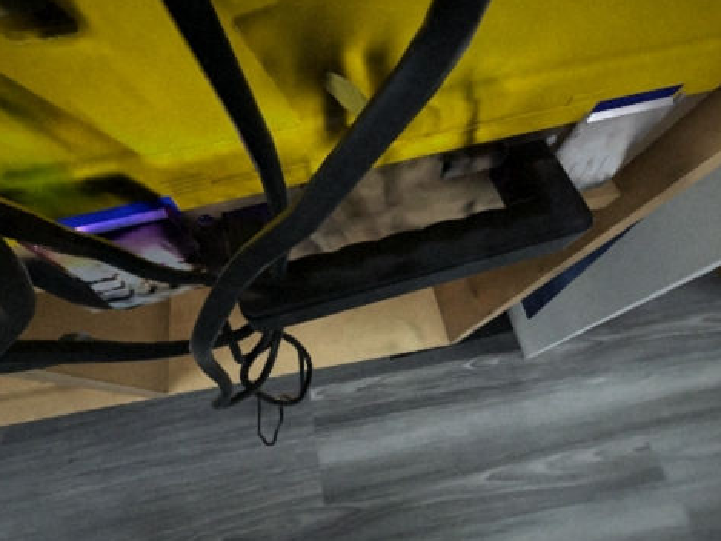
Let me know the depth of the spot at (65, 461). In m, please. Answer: 0.708 metres
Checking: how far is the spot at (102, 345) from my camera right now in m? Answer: 0.091 metres
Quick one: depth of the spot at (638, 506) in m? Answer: 0.771 metres
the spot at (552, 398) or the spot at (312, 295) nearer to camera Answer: the spot at (312, 295)
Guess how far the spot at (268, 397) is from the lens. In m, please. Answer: 0.256 metres
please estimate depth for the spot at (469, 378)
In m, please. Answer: 0.848 metres
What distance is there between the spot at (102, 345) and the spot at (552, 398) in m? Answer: 0.952 metres
